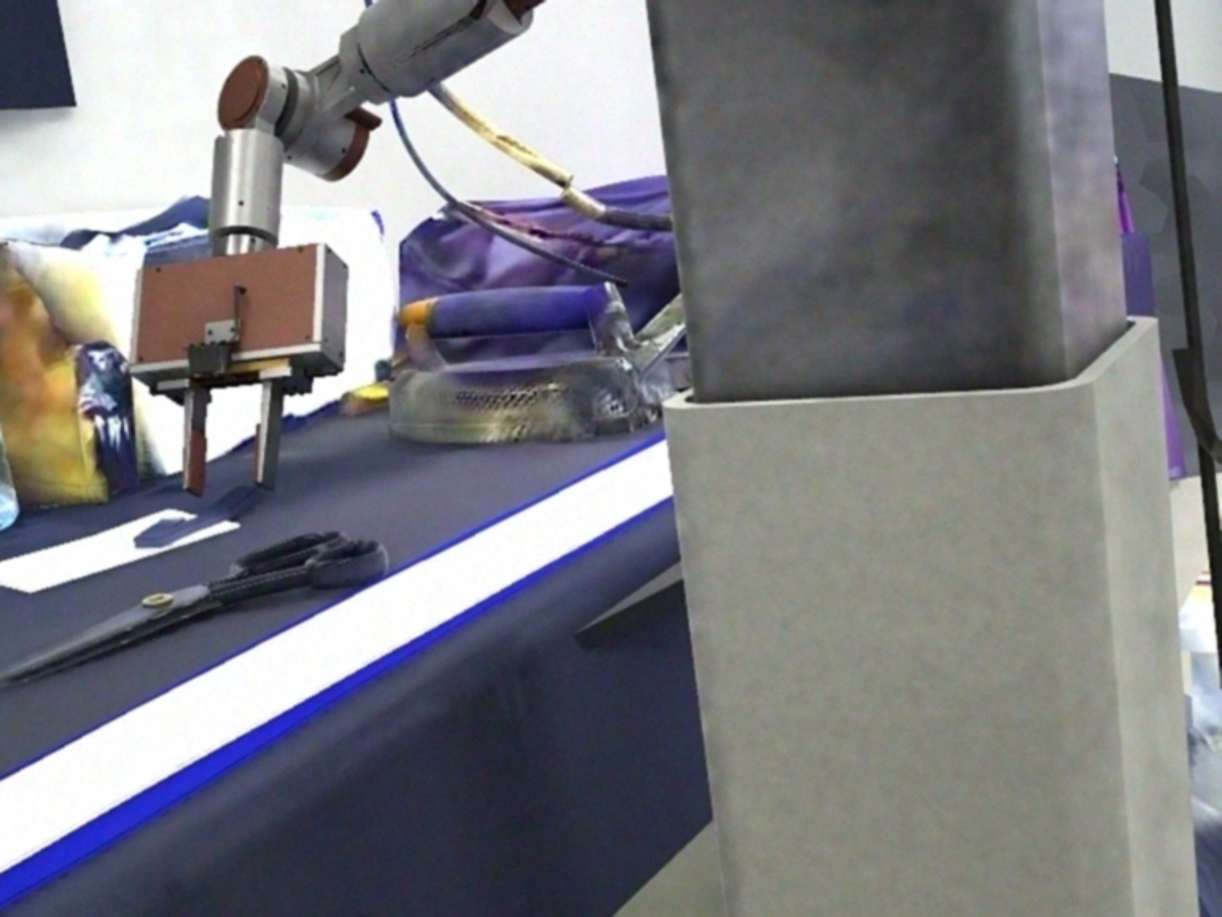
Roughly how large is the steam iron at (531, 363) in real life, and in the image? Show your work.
Real span ≈ 21.5 cm
Opposite edges: (401, 371), (665, 355)
Span in the image = √((665 - 401)² + (371 - 355)²) = 264 px
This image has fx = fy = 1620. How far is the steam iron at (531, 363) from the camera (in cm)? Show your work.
Distance from the camera = focal length · real span / span in the image = 1620 · 21.5 / 264 = 131.9 cm
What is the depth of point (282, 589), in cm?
86.2
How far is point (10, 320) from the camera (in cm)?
126.3
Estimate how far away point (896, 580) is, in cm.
52.3
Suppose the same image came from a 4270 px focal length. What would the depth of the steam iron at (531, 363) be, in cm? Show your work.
Distance from the camera = focal length · real span / span in the image = 4270 · 21.5 / 264 = 347.7 cm
